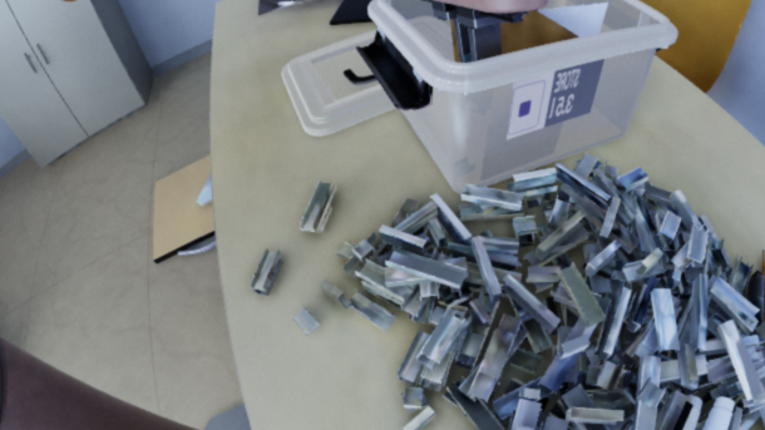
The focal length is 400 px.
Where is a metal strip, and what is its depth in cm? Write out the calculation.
Position in the image: (506, 198)
Edge pixels: (462, 191), (521, 202)
Span in pixels = √((521 - 462)² + (202 - 191)²) = 60 px
True span ≈ 4.6 cm
Depth = focal length × true span / span in pixels = 400 × 4.6 / 60 = 30.7 cm
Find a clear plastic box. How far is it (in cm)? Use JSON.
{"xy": [492, 108], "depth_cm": 27.1}
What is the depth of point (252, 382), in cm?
25.4
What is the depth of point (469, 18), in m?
0.23
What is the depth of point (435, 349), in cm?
23.2
